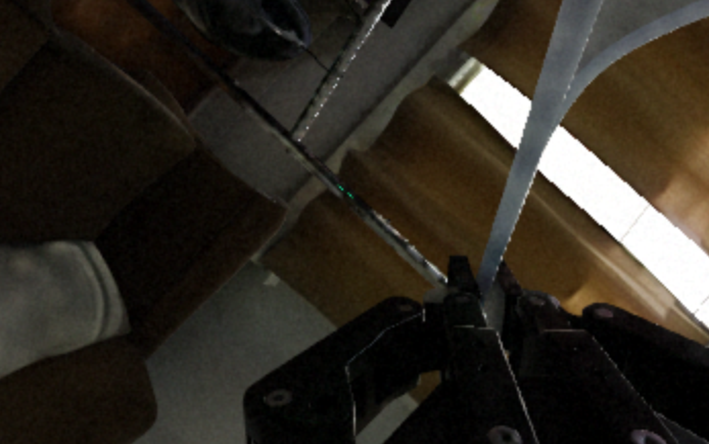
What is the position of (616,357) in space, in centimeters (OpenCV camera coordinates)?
(8.3, 4.2, 11.7)

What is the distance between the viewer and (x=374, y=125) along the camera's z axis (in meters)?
1.65

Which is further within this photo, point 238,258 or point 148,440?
point 148,440

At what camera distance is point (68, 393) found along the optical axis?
1044 millimetres

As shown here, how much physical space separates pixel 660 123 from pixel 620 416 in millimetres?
1703

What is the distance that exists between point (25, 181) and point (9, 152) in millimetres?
86

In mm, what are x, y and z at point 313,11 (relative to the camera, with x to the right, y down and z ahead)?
(-162, -910, 1805)

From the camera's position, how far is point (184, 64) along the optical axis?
5.425 ft

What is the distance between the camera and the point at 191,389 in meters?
1.70

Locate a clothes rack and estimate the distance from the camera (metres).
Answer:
[201, 60], 0.734 metres

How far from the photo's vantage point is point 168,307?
1303 mm

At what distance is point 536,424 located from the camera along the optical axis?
3.05 inches

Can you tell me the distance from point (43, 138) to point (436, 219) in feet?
3.67

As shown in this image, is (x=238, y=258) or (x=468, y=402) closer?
(x=468, y=402)

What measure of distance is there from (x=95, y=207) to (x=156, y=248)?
219mm

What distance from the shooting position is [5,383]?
36.75 inches

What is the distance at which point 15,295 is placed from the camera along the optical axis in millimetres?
909

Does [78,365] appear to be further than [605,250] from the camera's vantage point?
No
